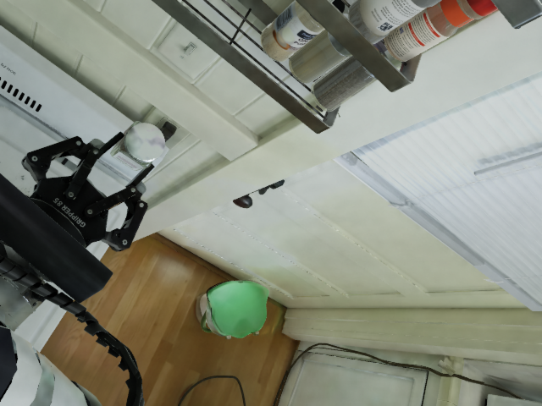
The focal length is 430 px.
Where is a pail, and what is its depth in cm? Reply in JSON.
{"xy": [223, 310], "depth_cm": 168.4}
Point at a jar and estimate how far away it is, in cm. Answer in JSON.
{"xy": [336, 91], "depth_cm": 51.0}
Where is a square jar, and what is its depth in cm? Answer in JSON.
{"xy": [146, 141], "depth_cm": 46.7}
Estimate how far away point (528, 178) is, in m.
0.738
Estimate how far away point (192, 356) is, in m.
1.821
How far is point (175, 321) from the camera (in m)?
1.810
